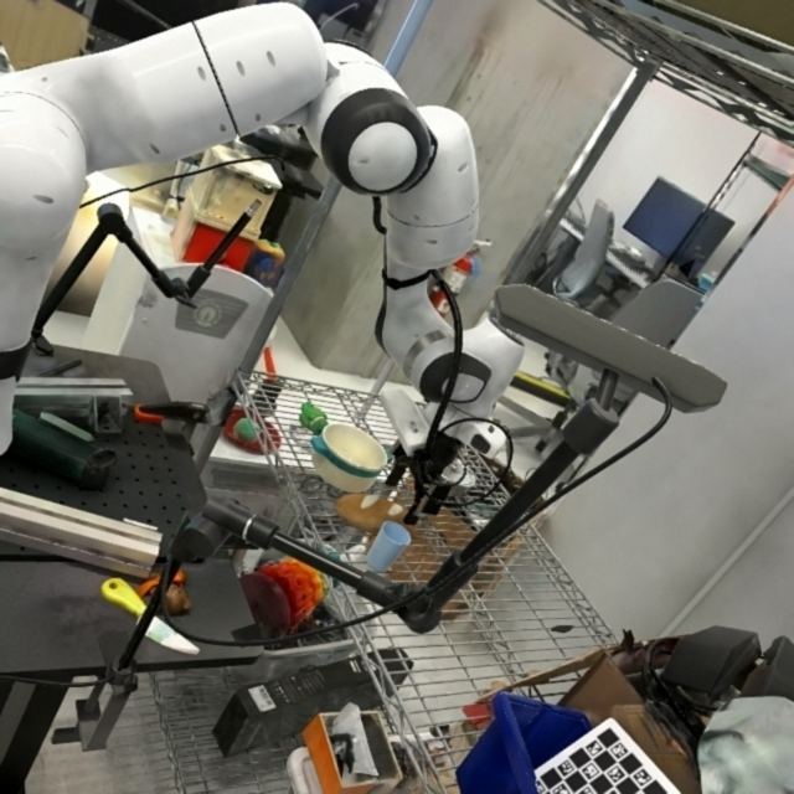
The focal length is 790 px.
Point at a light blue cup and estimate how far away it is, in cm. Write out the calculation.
Pixel: (385, 551)
Edge pixels: (377, 571), (400, 524)
Apparent size = sqrt((400 - 377)**2 + (571 - 524)**2) = 52 px
Real size ~ 7.9 cm
Distance = focal length * real size / apparent size = 790 * 7.9 / 52 = 120.0 cm
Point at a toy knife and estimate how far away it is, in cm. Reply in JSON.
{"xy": [124, 597], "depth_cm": 87.0}
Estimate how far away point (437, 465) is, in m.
1.208
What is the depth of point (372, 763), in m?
1.349
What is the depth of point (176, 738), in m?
1.647
